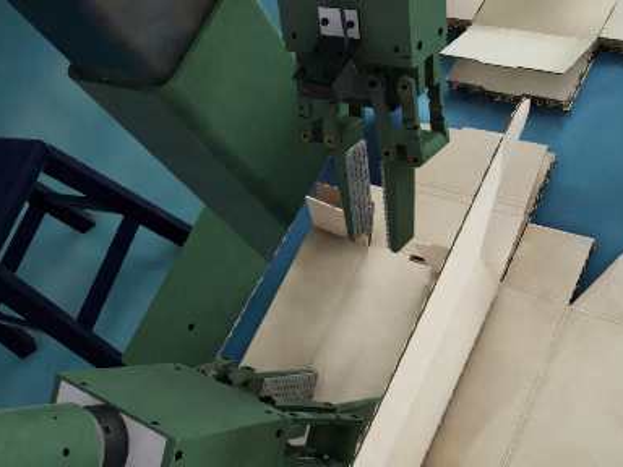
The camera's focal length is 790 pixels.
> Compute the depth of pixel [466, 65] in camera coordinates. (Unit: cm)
68.6 cm.
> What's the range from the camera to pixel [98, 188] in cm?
154.0 cm.
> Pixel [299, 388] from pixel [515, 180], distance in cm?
22.3 cm.
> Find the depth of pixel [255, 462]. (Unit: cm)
42.1 cm.
